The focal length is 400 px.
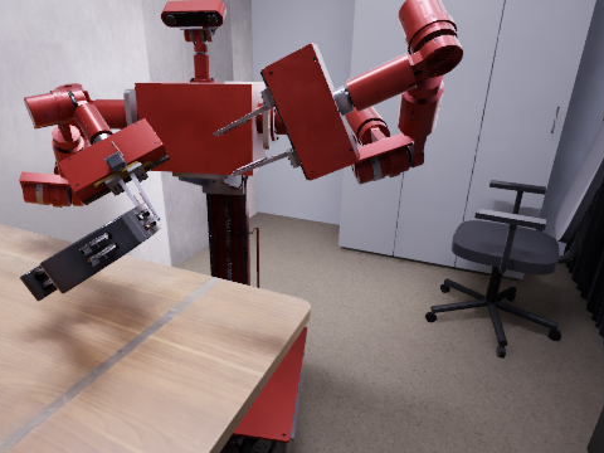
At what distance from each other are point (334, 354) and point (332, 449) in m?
0.527

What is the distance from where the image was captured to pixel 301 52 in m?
0.514

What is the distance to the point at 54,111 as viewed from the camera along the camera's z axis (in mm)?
695

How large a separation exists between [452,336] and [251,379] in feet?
5.919

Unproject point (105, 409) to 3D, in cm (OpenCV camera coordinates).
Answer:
(-25.7, 23.8, 50.9)

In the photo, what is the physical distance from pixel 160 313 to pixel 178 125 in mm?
520

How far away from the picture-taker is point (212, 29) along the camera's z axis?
983 millimetres

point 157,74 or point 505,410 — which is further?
point 157,74

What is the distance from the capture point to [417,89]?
0.578 m

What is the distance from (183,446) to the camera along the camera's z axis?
0.468 metres

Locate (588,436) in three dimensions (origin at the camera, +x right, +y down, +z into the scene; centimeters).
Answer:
(106.8, 78.5, 160.0)

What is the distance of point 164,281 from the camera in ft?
2.697

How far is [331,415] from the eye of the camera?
161.2 centimetres

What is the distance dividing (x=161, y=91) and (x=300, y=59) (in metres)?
0.601

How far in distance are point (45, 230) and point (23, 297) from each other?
122.8 centimetres

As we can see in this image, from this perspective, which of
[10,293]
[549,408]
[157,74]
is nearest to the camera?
[10,293]

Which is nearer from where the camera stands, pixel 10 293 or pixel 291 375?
pixel 10 293

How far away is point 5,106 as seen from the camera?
5.060 ft

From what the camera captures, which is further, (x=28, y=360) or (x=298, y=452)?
(x=298, y=452)

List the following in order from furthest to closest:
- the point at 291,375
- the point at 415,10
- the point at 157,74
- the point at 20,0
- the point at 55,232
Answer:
the point at 157,74 → the point at 55,232 → the point at 20,0 → the point at 291,375 → the point at 415,10

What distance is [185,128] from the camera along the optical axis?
101.8 cm

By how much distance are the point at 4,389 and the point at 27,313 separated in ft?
0.644

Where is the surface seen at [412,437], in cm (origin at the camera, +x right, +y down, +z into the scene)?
(40.6, 78.6, 154.3)
